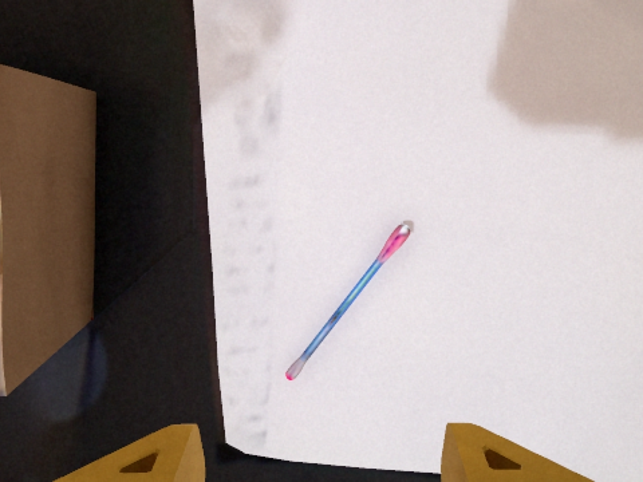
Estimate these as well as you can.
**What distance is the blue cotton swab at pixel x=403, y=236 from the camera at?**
around 9.7 inches

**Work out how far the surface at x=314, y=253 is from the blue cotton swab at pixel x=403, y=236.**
around 1.4 inches

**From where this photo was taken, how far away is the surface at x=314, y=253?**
around 10.0 inches

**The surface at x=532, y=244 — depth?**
around 9.9 inches

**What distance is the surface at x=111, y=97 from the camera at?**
around 9.8 inches

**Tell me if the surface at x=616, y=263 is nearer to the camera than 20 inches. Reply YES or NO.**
YES

